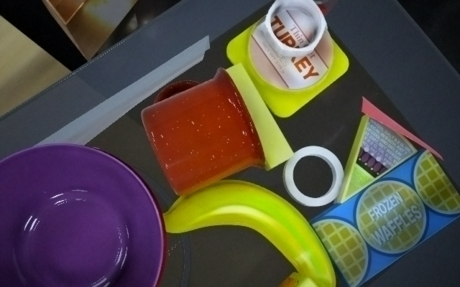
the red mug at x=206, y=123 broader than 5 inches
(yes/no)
No
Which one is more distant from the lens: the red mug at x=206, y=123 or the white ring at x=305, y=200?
The white ring
